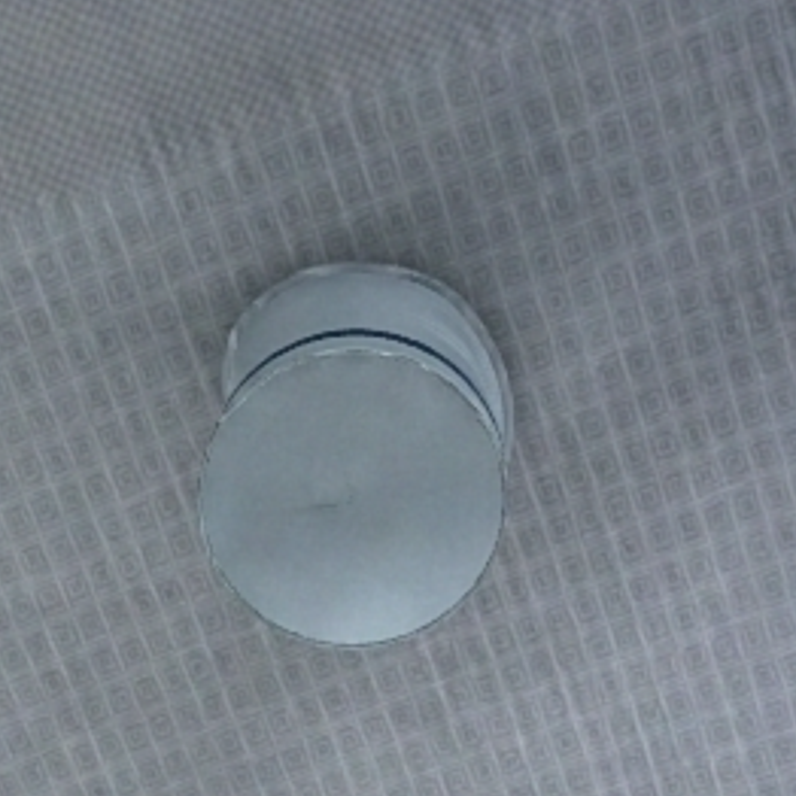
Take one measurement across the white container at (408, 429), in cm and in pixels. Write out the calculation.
Real size ~ 4.9 cm
Opposite edges: (206, 444), (506, 467)
Size in pixels = sqrt((506 - 206)**2 + (467 - 444)**2) = 301 px
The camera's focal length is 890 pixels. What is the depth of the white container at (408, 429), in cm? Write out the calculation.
Distance from the camera = focal length * real size / size in pixels = 890 * 4.9 / 301 = 14.5 cm
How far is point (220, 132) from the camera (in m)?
0.217
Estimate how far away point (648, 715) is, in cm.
23.7
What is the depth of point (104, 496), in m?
0.232
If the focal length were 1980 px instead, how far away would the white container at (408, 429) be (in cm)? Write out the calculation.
Distance from the camera = focal length * real size / size in pixels = 1980 * 4.9 / 301 = 32.2 cm
